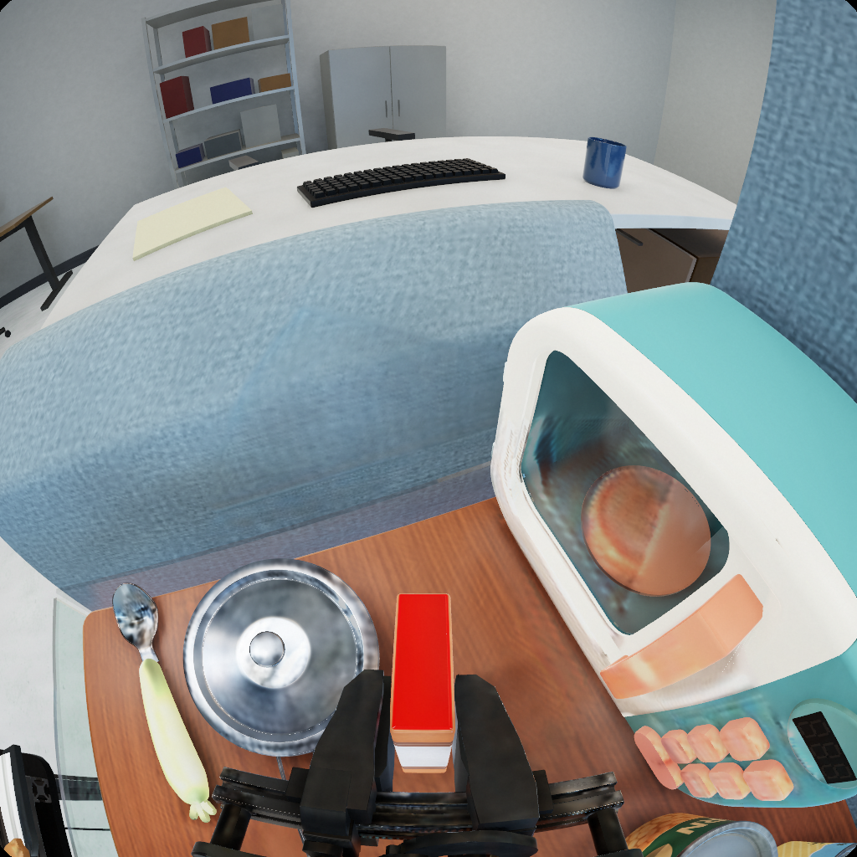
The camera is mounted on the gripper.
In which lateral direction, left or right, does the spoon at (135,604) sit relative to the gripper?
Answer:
Left.
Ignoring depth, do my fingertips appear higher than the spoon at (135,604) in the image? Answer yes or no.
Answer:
No.
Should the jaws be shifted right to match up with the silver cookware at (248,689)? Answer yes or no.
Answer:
No.
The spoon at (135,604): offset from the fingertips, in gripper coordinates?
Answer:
Left: 0.180m, down: 0.043m and forward: 0.077m.
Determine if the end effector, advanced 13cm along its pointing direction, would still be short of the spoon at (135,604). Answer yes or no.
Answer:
No.
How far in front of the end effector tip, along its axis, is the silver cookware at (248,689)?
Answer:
0.033m.
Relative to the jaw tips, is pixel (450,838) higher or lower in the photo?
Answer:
Lower.
